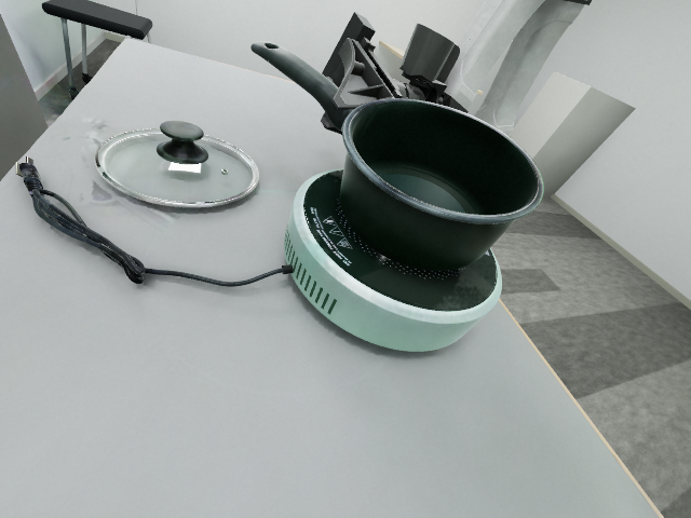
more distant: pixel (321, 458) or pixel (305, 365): pixel (305, 365)
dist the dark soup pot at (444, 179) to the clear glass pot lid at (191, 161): 0.331 m
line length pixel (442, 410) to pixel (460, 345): 0.088 m
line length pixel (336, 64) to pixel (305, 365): 0.404 m
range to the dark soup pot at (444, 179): 0.370 m
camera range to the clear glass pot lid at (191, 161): 0.366 m
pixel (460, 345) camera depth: 0.332 m
